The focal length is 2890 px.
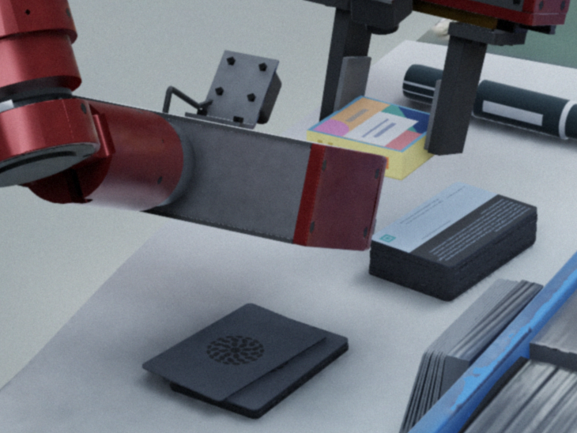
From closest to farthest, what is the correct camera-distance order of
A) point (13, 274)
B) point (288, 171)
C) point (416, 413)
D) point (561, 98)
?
point (288, 171) < point (416, 413) < point (561, 98) < point (13, 274)

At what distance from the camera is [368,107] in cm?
150.0

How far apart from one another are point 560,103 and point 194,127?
50.2cm

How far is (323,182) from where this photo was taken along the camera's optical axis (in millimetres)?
1228

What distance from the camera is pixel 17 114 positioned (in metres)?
1.10

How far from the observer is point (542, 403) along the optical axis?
4.366 ft

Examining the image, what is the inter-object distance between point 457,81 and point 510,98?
0.26 metres

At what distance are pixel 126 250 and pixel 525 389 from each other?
190.2cm

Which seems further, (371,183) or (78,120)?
(371,183)

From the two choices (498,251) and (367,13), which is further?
(498,251)

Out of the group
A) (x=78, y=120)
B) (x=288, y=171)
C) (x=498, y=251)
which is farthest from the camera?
(x=498, y=251)

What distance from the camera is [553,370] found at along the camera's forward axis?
4.451ft

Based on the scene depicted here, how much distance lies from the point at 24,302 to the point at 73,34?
1999mm

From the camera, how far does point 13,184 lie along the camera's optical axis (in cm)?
114.0

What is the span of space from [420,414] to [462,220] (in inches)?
7.64

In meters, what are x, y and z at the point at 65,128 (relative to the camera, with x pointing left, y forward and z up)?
(0.085, 1.106, 0.034)

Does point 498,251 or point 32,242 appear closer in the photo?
point 498,251

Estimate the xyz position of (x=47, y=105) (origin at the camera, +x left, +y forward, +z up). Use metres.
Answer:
(0.092, 1.105, 0.042)

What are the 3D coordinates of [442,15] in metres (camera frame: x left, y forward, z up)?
(-0.078, 1.459, 0.101)

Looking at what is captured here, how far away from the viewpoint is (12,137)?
1.10 metres

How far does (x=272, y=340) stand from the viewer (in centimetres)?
148.1

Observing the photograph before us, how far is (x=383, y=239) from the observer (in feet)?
5.08

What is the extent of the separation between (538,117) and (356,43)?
0.23m
